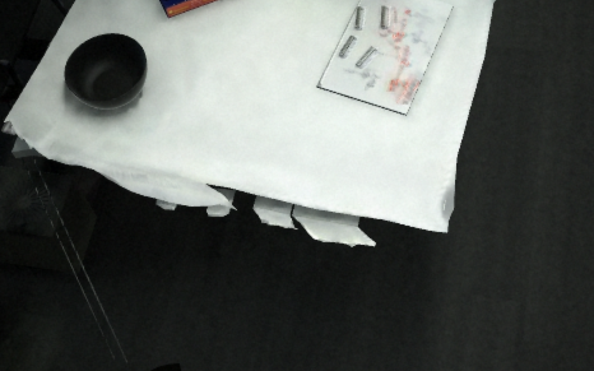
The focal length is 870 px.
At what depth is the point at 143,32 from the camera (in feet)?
6.210

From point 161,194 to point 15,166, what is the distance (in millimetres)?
974

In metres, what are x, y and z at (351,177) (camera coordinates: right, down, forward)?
(0.105, -0.015, 1.691)

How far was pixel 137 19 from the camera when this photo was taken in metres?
1.911

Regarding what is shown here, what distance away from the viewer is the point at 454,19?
186.0 centimetres

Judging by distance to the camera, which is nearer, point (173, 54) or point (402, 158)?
point (402, 158)

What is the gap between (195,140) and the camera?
5.719ft

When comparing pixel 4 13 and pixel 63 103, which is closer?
pixel 63 103

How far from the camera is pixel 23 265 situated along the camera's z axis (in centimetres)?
259.3

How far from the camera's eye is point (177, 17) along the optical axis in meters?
1.908

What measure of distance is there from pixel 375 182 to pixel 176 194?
1.264 feet

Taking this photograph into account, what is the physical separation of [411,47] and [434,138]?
22.5 cm

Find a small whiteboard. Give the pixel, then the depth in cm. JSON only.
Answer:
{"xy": [413, 45], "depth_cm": 182.9}

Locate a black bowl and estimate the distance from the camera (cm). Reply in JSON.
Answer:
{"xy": [108, 86], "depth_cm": 182.6}

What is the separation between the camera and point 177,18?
6.255ft

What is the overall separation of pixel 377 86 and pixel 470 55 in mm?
209

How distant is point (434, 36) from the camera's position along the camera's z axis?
72.34 inches

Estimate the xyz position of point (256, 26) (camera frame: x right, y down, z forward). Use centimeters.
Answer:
(-8.7, -34.5, 188.4)

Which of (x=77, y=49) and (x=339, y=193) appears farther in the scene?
(x=77, y=49)
